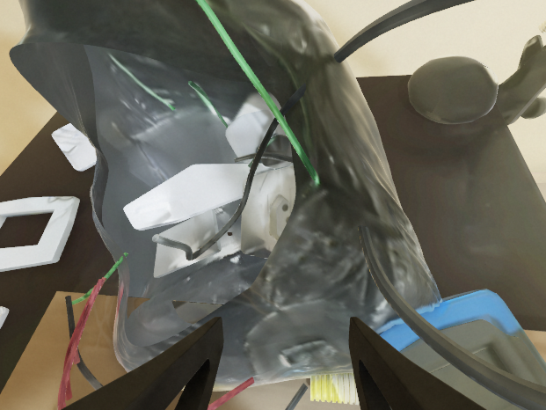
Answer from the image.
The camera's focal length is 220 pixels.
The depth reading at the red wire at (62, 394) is 14 cm.
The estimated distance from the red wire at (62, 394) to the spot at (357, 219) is 19 cm.
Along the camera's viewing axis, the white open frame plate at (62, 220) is 27 cm out.
